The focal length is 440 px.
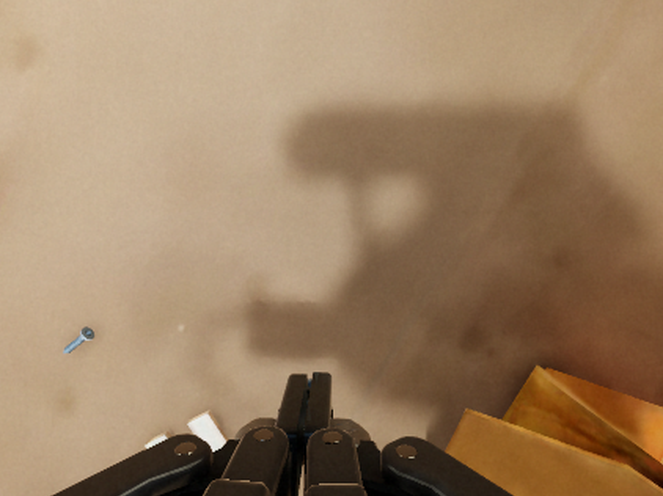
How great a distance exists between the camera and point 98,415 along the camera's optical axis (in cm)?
22.9

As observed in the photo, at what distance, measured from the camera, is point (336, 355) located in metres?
0.220

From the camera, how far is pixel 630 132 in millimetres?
199

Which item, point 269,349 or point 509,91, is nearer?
point 509,91

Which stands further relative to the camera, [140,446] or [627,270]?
[140,446]

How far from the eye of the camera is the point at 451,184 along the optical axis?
20.5 cm

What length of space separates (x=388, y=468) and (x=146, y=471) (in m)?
0.055

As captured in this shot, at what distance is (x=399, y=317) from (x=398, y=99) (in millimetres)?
104

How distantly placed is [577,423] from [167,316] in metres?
0.186

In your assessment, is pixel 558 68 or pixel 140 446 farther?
pixel 140 446

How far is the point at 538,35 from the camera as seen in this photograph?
0.193 metres

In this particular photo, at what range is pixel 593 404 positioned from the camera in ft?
0.568

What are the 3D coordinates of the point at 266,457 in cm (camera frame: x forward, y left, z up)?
(10.9, 1.5, -4.9)

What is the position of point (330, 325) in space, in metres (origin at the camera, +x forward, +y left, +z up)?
(0.218, 0.000, -0.036)

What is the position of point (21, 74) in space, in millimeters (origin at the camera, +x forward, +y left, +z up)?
(201, 148, 84)

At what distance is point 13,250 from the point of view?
21.6cm

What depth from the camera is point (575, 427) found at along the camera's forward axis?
0.184 m

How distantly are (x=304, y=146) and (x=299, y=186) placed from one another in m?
0.019

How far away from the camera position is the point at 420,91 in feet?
0.650

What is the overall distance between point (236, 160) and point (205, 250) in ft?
0.151

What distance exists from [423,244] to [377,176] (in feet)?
0.128
